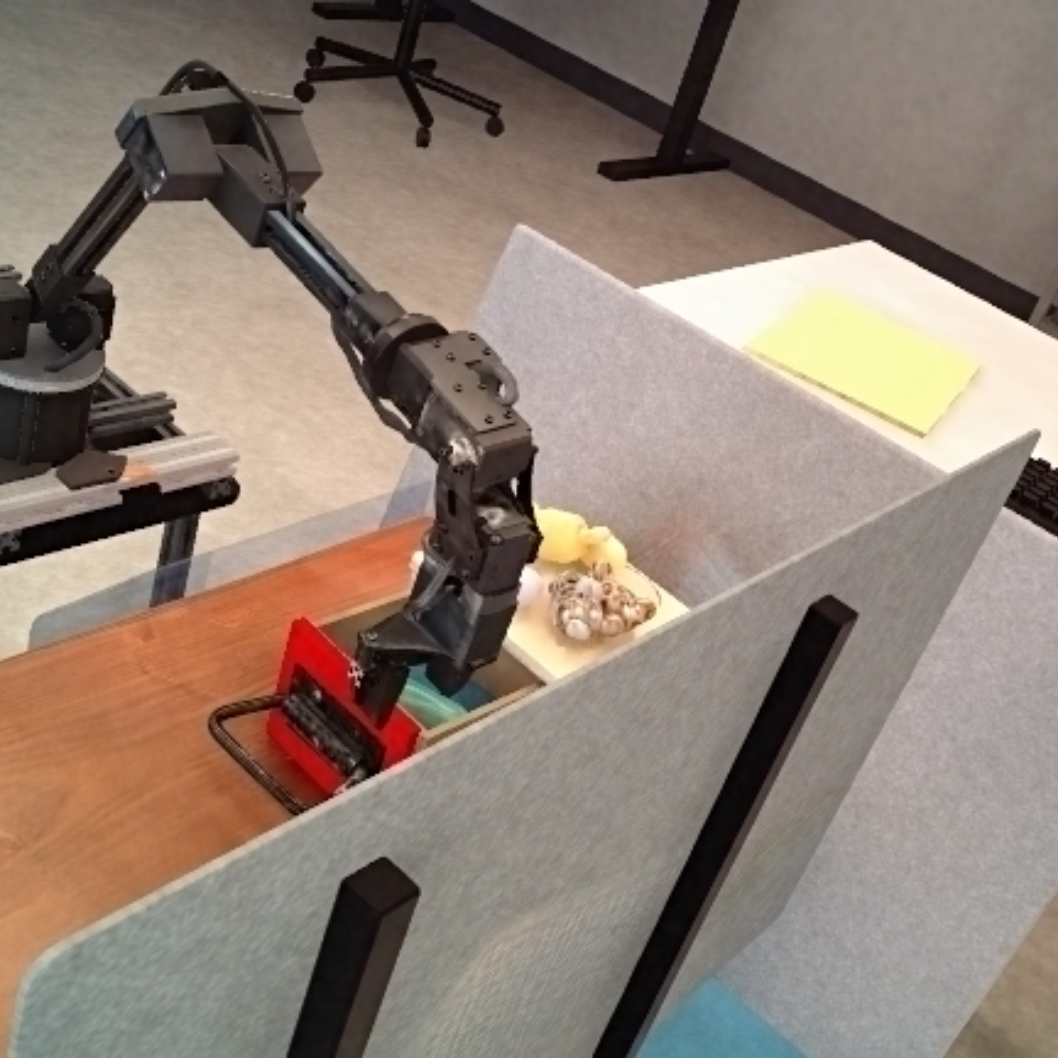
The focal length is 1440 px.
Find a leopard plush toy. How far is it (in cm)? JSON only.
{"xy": [603, 596], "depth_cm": 92.7}
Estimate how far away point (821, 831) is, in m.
1.019
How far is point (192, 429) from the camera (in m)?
2.457
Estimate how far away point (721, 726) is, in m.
0.685
